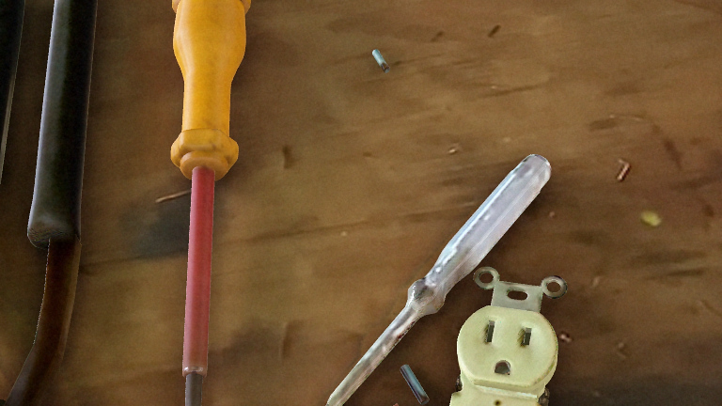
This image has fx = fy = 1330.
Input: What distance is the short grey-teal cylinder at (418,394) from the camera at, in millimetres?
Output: 460
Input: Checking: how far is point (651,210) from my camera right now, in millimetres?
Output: 499
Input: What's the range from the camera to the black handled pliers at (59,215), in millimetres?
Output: 498
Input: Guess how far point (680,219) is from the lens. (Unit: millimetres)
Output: 496
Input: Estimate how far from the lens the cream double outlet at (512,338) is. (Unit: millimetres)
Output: 454
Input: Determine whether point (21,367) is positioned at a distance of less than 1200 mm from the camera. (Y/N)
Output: Y
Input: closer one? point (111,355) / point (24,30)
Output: point (111,355)
